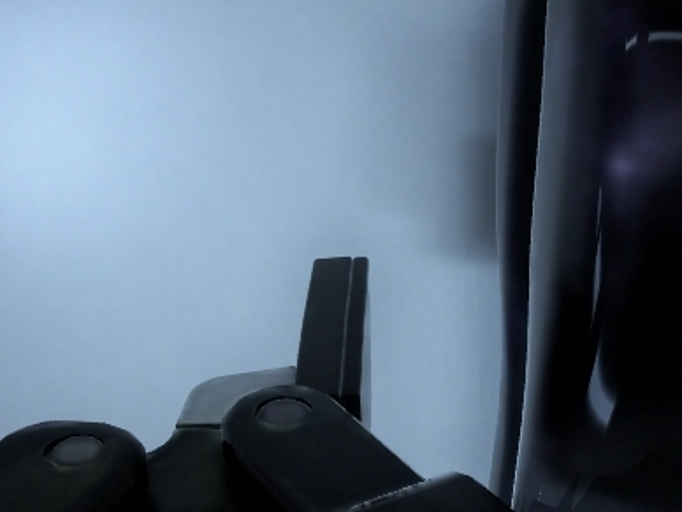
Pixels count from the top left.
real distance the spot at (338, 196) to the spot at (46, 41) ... 48 millimeters
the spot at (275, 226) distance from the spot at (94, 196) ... 28 millimeters
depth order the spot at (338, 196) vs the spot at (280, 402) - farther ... the spot at (338, 196)
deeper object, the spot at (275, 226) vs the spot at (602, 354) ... the spot at (275, 226)
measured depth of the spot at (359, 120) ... 181 millimeters
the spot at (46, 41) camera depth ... 179 millimeters
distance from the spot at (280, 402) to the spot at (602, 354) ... 40 millimeters
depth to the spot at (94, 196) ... 188 millimeters
